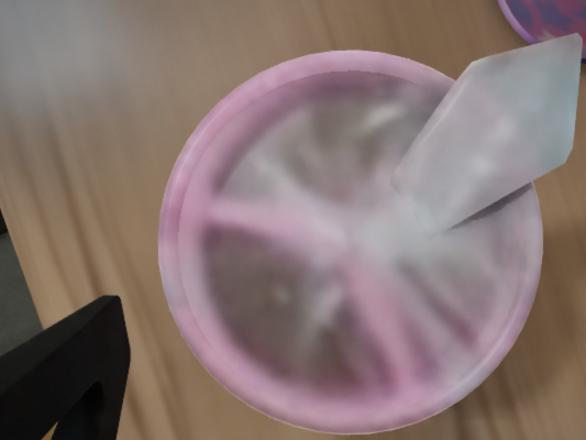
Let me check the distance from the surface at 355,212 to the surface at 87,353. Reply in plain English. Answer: distance from the surface at 355,212 to the surface at 87,353 is roughly 0.045 m
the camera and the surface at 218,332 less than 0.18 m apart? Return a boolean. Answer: true
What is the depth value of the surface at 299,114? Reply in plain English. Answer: The distance from the camera to the surface at 299,114 is 0.105 m.
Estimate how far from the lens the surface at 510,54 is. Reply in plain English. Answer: From the viewpoint of this photo, the surface at 510,54 is 0.097 m away.
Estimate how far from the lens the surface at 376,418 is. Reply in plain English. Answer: In this image, the depth of the surface at 376,418 is roughly 0.105 m.
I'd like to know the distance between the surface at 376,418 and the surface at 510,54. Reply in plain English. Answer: The distance separating the surface at 376,418 and the surface at 510,54 is roughly 0.060 m.
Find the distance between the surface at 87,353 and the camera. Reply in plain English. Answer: Along the camera's viewing axis, the surface at 87,353 is 0.096 m out.
